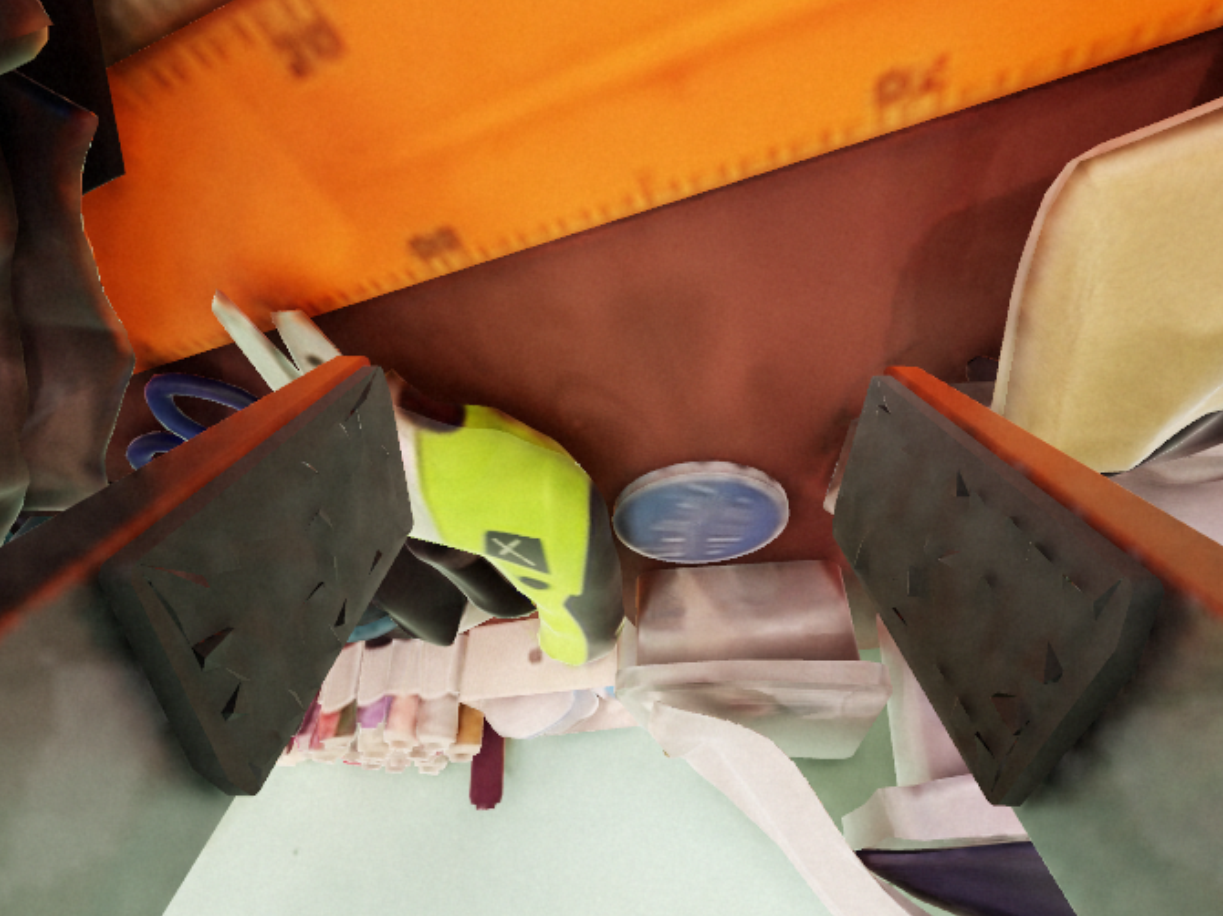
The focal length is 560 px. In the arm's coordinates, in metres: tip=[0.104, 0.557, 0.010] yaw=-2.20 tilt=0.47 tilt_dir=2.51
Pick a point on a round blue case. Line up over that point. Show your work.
Round blue case: pixel (701, 495)
Going straight down, the gripper lands at: (627, 167)
Gap right in the picture ≈ 0.032 m
Gap up in the picture ≈ -0.117 m
Picture right, in the arm's axes = (cos(yaw), sin(yaw)) = (cos(-2.20), sin(-2.20)) = (-0.589, -0.808)
Picture up, in the arm's axes = (-sin(yaw), cos(yaw)) = (0.808, -0.589)
Move = gap right × picture right + gap up × picture up = 0.032 × (-0.589, -0.808) + (-0.117) × (0.808, -0.589) = (-0.113, 0.043) m
Target = tip + move = (0.104, 0.557) + (-0.113, 0.043) = (-0.009, 0.600) m
Distance to move = √((-0.113)² + 0.043²) = 0.121 m
Already lined up (within 0.02 m)? 0.121 ≥ 0.02, so no
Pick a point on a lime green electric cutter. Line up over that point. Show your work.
Lime green electric cutter: pixel (521, 493)
Going straight down, the gripper lands at: (627, 167)
Gap right in the picture ≈ -0.031 m
Gap up in the picture ≈ -0.087 m
Picture right, in the arm's axes = (cos(yaw), sin(yaw)) = (cos(-2.20), sin(-2.20)) = (-0.589, -0.808)
Picture up, in the arm's axes = (-sin(yaw), cos(yaw)) = (0.808, -0.589)
Move = gap right × picture right + gap up × picture up = -0.031 × (-0.589, -0.808) + (-0.087) × (0.808, -0.589) = (-0.052, 0.076) m
Target = tip + move = (0.104, 0.557) + (-0.052, 0.076) = (0.052, 0.633) m
Distance to move = √((-0.052)² + 0.076²) = 0.092 m
Already lined up (within 0.02 m)? 0.092 ≥ 0.02, so no
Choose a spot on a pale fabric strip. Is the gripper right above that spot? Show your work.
Pale fabric strip: pixel (798, 822)
Going straight down, the gripper lands at: (627, 167)
Gap right in the picture ≈ 0.071 m
Gap up in the picture ≈ -0.183 m
Picture right, in the arm's axes = (cos(yaw), sin(yaw)) = (cos(-2.20), sin(-2.20)) = (-0.589, -0.808)
Picture up, in the arm's axes = (-sin(yaw), cos(yaw)) = (0.808, -0.589)
Move = gap right × picture right + gap up × picture up = 0.071 × (-0.589, -0.808) + (-0.183) × (0.808, -0.589) = (-0.190, 0.050) m
Target = tip + move = (0.104, 0.557) + (-0.190, 0.050) = (-0.086, 0.607) m
Distance to move = √((-0.190)² + 0.050²) = 0.196 m
Lined up (within 0.02 m)? 0.196 ≥ 0.02, so no
